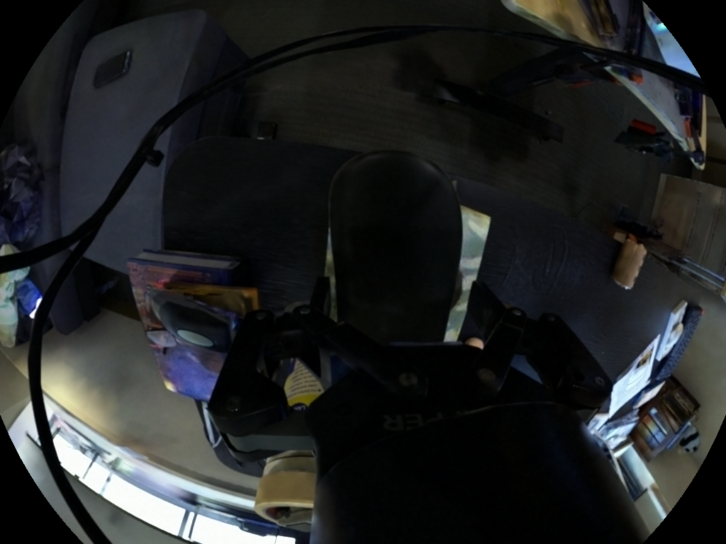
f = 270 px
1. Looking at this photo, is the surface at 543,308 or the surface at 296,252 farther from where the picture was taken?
surface at 543,308
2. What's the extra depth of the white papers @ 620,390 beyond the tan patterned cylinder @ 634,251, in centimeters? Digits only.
21.9
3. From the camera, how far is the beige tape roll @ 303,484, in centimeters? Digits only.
14.5
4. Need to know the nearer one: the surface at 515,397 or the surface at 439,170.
surface at 515,397
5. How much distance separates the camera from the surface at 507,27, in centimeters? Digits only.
69.1
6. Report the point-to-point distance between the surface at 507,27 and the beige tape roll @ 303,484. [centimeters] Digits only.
148.3
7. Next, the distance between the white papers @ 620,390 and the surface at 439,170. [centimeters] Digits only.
96.0
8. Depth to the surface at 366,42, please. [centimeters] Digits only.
7.6
